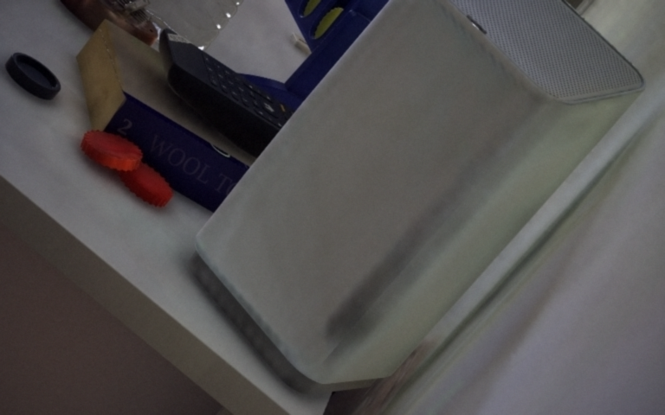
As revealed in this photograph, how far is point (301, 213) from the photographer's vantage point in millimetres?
794

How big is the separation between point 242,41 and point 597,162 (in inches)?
17.25

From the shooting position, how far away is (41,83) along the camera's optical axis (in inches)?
34.74

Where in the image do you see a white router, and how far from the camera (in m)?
[359, 199], 0.780 m

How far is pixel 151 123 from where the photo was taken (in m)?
0.882

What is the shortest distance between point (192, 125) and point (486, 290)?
188mm

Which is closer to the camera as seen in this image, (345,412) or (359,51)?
(359,51)

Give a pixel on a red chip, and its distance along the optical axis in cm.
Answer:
(101, 150), 85.0 cm

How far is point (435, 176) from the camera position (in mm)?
763

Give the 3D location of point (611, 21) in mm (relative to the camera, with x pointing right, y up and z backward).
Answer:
(286, 191, -1679)

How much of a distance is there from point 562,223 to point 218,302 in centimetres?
17.5

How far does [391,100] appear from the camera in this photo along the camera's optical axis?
776mm

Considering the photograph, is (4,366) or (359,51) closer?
(359,51)

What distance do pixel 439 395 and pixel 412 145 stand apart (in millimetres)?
122

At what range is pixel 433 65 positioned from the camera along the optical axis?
0.767m

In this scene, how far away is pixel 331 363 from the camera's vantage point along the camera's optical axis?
792 millimetres

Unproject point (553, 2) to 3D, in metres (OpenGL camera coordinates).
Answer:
(0.113, 0.105, -0.839)

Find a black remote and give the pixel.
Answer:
[226,90]

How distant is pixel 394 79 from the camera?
2.545ft

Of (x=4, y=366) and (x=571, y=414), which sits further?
(x=4, y=366)
